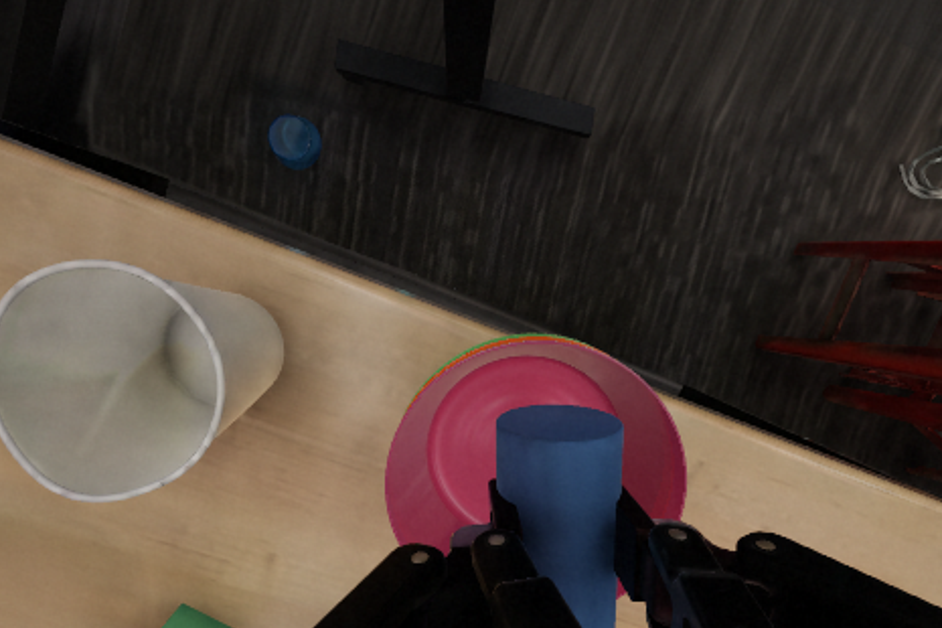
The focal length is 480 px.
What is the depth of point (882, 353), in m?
0.92
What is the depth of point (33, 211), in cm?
22.9
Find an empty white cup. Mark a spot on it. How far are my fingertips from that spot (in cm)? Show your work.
Where the fingertips would meet: pixel (553, 506), depth ≈ 16.4 cm
Empty white cup: pixel (69, 383), depth ≈ 18.6 cm
Forward = object depth - fingertip depth = 18.6 - 16.4 = 2.2 cm
Right of the fingertips ≈ -18.1 cm
Down from the fingertips ≈ -3.9 cm
Straight-line distance = sqrt(forward^2 + right^2 + down^2) = sqrt(2.2^2 + (-18.1)^2 + (-3.9)^2) = 18.6 cm
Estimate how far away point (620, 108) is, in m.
1.17
